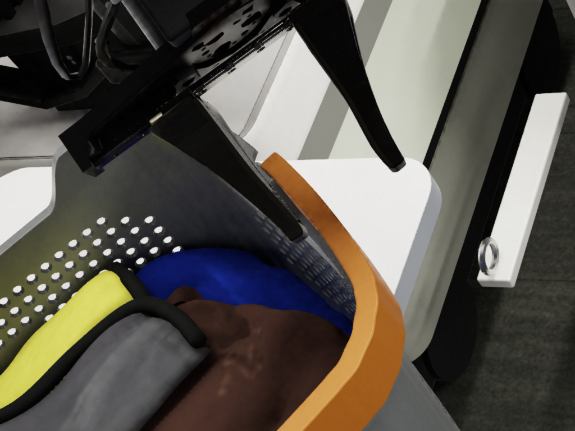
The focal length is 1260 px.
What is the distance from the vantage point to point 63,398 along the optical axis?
65.6cm

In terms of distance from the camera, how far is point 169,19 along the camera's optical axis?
0.486m

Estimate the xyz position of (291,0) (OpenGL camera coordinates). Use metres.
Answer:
(0.001, 0.088, -0.514)

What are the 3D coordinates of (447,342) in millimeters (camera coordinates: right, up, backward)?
(202, -161, -1589)

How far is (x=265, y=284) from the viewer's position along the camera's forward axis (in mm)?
704

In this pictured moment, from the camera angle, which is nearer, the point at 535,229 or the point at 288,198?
the point at 288,198

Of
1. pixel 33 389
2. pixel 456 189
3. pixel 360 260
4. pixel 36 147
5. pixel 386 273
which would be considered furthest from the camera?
pixel 456 189

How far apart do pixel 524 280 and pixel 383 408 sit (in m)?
1.194

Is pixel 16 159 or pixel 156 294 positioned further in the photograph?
pixel 16 159

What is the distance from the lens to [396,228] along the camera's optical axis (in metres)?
0.800

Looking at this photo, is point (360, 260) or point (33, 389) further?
point (33, 389)

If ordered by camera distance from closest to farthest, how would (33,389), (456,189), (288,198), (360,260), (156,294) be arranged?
(360,260), (288,198), (33,389), (156,294), (456,189)

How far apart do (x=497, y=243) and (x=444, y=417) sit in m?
0.804

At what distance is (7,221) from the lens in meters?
1.011

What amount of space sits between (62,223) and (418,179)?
0.241m

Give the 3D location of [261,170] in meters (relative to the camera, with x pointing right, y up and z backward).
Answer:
(-0.012, 0.021, -0.592)

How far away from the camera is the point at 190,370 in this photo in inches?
25.01

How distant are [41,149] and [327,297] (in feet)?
2.321

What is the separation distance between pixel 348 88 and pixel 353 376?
114 mm

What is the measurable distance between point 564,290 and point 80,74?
1.217 meters

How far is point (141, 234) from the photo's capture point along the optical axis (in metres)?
0.729

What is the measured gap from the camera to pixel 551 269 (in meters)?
1.666

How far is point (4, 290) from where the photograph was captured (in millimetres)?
708
